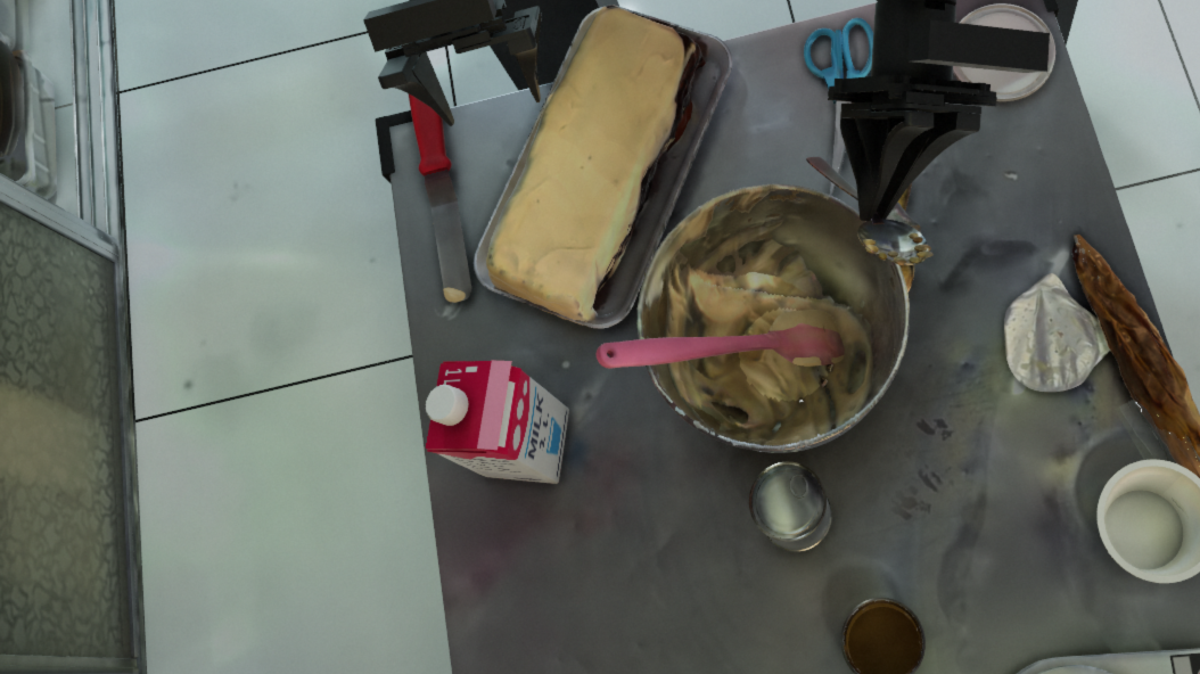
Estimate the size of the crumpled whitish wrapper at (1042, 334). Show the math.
True size ≈ 9.5 cm
Edges: (1012, 302), (1085, 378)
Size in pixels = √((1085 − 1012)² + (378 − 302)²) = 105 px
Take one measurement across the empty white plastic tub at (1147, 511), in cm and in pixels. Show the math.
True size ≈ 9.8 cm
Edges: (1159, 459), (1159, 582)
Size in pixels = 582 − 459 = 123 px
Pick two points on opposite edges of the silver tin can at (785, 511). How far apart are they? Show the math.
True size ≈ 6.5 cm
Edges: (764, 533), (819, 478)
Size in pixels = √((819 − 764)² + (533 − 478)²) = 78 px
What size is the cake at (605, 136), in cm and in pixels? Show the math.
True size ≈ 29.7 cm
Edges: (528, 300), (659, 23)
Size in pixels = √((659 − 528)² + (300 − 23)²) = 306 px
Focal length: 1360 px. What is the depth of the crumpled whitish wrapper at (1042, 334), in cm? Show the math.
Depth = focal length × true size / size in pixels = 1360 × 9.5 / 105 = 123.0 cm
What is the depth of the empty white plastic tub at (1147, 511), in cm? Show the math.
Depth = focal length × true size / size in pixels = 1360 × 9.8 / 123 = 108.4 cm
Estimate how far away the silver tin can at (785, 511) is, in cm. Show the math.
Depth = focal length × true size / size in pixels = 1360 × 6.5 / 78 = 113.3 cm
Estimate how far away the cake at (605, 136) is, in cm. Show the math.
Depth = focal length × true size / size in pixels = 1360 × 29.7 / 306 = 132.0 cm
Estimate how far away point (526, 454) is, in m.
1.159
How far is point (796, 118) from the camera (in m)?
1.374
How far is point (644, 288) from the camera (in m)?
1.127
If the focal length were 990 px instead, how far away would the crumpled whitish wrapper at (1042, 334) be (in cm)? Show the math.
Depth = focal length × true size / size in pixels = 990 × 9.5 / 105 = 89.6 cm
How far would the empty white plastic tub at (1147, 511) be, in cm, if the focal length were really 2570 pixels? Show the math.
Depth = focal length × true size / size in pixels = 2570 × 9.8 / 123 = 204.8 cm
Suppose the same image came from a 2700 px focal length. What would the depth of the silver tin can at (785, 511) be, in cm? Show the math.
Depth = focal length × true size / size in pixels = 2700 × 6.5 / 78 = 225.0 cm
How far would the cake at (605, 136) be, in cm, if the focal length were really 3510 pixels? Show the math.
Depth = focal length × true size / size in pixels = 3510 × 29.7 / 306 = 340.7 cm
